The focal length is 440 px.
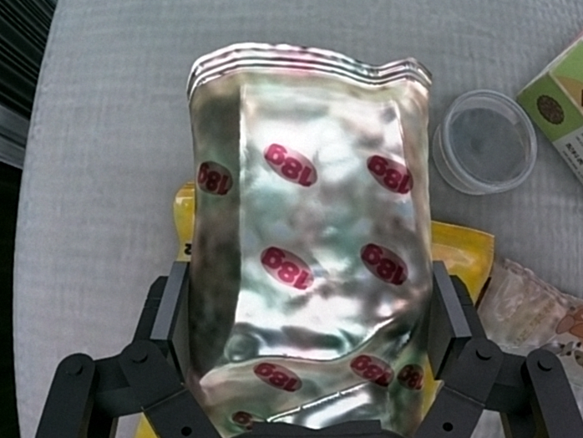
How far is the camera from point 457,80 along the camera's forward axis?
10.83 inches

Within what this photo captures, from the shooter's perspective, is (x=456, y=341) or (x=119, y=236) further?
(x=119, y=236)

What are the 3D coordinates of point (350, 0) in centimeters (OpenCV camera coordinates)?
(4.2, -15.4, 28.3)

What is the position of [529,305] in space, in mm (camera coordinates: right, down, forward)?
(141, 51, 230)

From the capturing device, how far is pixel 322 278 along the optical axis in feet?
0.41

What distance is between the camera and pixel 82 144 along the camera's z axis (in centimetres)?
27.4

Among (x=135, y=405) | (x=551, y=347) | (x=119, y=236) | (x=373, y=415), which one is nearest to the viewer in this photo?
(x=135, y=405)

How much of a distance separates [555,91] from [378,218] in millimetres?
187

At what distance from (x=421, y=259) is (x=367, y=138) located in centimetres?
4.1

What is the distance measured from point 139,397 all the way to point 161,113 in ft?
0.70

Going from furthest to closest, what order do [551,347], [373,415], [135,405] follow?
1. [551,347]
2. [373,415]
3. [135,405]

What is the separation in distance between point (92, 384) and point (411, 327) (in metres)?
0.09

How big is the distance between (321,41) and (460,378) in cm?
23.9

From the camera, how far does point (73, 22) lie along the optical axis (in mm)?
285

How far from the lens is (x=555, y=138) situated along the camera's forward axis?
0.849 feet

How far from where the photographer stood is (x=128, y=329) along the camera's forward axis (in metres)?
0.26

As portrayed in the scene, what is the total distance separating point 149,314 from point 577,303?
0.809 ft

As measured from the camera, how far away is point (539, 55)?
0.28 m

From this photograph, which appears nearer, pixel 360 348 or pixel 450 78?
pixel 360 348

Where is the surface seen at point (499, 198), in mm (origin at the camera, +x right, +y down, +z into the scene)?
(136, -13, 266)

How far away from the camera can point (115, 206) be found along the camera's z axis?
269mm

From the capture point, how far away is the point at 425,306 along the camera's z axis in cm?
12.9
